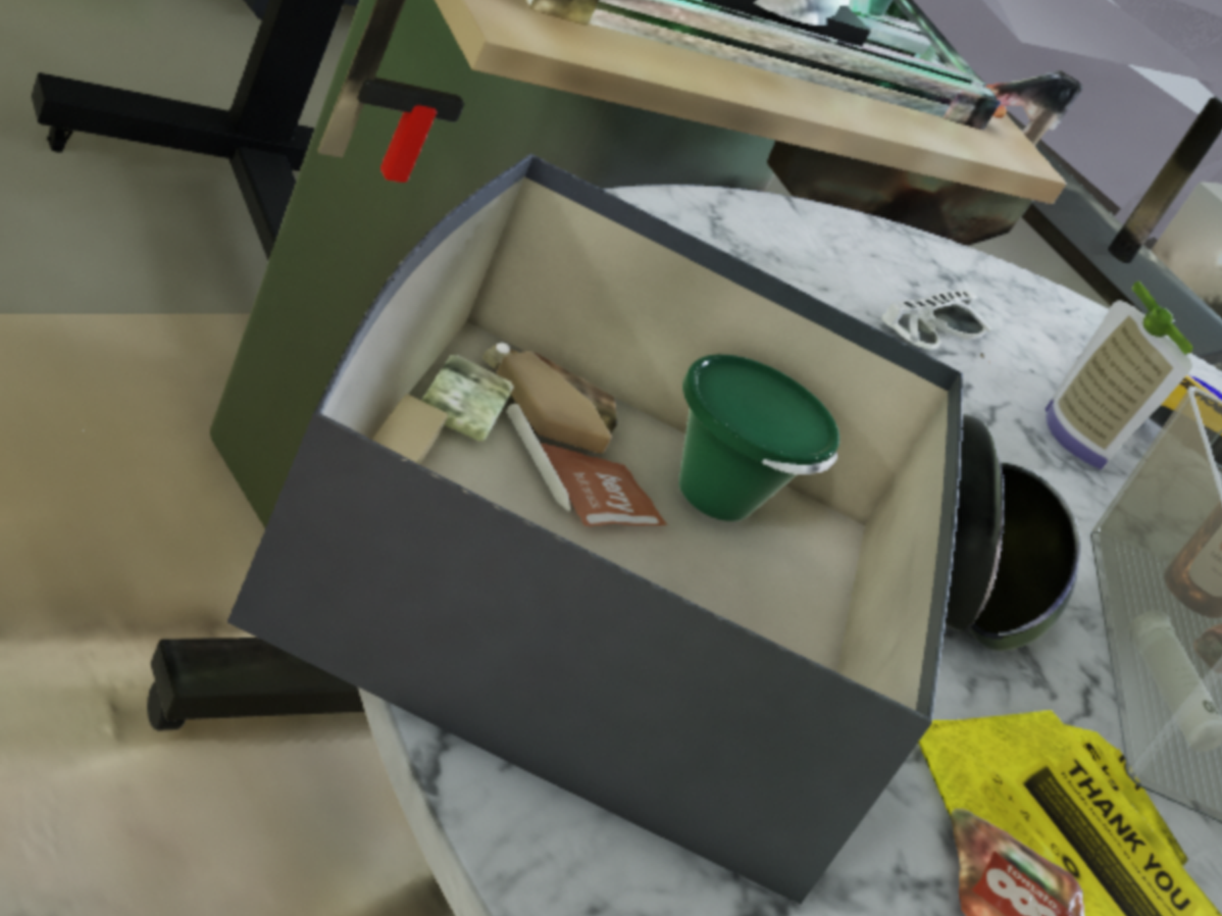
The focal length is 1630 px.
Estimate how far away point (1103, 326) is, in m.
1.19
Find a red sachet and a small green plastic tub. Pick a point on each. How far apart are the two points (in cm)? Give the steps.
Red sachet: at (1009, 897), depth ≈ 75.2 cm
Small green plastic tub: at (779, 442), depth ≈ 86.2 cm
Gap across the image ≈ 23.2 cm
Depth gap = 86.2 - 75.2 = 11.0 cm
Straight-line distance = sqrt(gap across the image^2 + depth gap^2) = sqrt(23.2^2 + 11.0^2) = 25.7 cm
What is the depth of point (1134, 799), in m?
0.88
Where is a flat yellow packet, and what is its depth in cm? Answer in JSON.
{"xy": [1105, 842], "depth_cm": 82.9}
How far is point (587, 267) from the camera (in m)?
0.92
